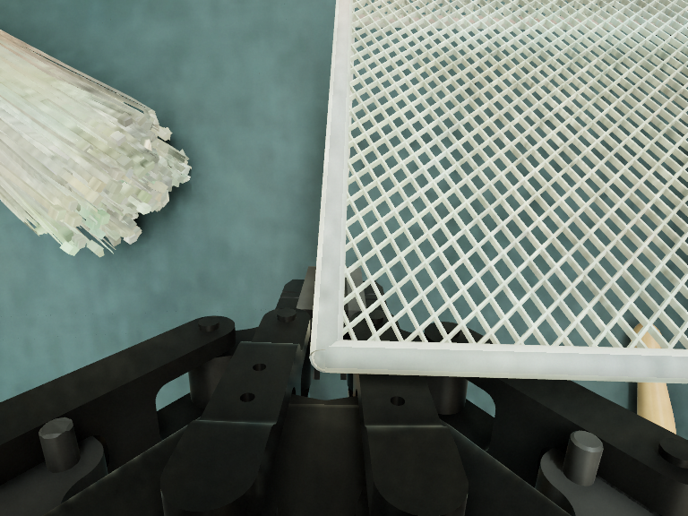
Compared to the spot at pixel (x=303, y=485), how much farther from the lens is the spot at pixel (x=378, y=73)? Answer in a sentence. Behind the spot at pixel (x=303, y=485), at a greater camera distance, sits the spot at pixel (x=378, y=73), by 18.2 cm.
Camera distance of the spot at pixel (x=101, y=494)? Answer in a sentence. From the lens, the spot at pixel (x=101, y=494) is about 6.2 cm away.
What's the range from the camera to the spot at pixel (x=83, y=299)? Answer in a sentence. Looking through the camera, the spot at pixel (x=83, y=299) is about 24.3 cm away.
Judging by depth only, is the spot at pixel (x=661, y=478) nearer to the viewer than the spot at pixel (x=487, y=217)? Yes
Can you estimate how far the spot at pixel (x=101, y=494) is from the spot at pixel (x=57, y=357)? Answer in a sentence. A straight line from the spot at pixel (x=57, y=357) to the spot at pixel (x=101, y=494) would be 21.7 cm long.
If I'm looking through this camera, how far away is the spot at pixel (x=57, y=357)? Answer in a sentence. The distance from the camera to the spot at pixel (x=57, y=357) is 24.1 cm.
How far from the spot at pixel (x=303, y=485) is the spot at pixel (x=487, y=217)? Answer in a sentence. In the real scene, the spot at pixel (x=487, y=217) and the spot at pixel (x=303, y=485) are separated by 20.0 cm, point to point.
